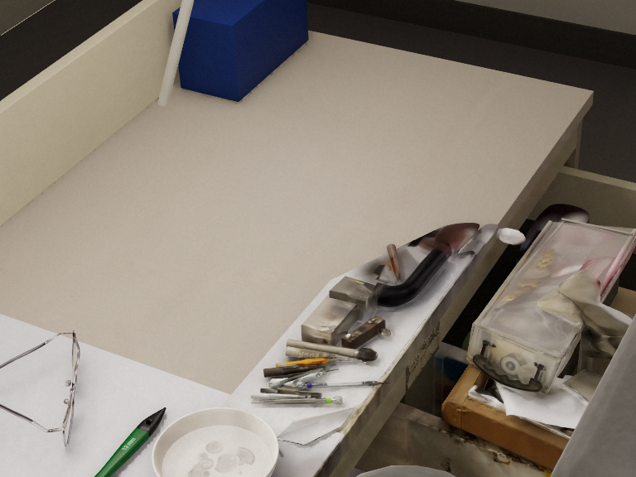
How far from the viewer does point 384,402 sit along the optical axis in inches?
47.94

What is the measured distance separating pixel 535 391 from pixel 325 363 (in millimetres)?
199

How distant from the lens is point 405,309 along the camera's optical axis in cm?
125.3

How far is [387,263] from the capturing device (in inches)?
51.71

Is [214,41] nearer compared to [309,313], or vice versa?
[309,313]

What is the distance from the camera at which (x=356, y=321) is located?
1.238 metres

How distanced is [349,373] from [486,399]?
13.6cm

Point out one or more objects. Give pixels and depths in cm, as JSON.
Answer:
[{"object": "clear plastic box", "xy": [515, 355], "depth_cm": 121.5}, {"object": "brown case holder block", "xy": [363, 334], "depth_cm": 120.5}, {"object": "metal eyeglasses", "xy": [71, 404], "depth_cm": 110.9}, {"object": "grey block", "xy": [347, 291], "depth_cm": 122.9}]

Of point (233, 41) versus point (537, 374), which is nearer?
point (537, 374)

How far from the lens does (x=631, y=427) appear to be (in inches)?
21.36

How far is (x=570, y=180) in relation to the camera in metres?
1.622

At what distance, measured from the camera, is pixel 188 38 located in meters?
1.572

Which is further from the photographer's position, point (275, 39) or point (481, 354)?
point (275, 39)

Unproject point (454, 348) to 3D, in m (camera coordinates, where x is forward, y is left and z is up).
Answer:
(1.325, -0.139, -0.112)

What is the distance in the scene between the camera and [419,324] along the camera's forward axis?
1.235 meters

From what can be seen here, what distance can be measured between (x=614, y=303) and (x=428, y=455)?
0.896 feet

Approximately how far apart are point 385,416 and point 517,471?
13.3 cm

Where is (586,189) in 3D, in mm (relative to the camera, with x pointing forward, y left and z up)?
(1618, -335, 61)
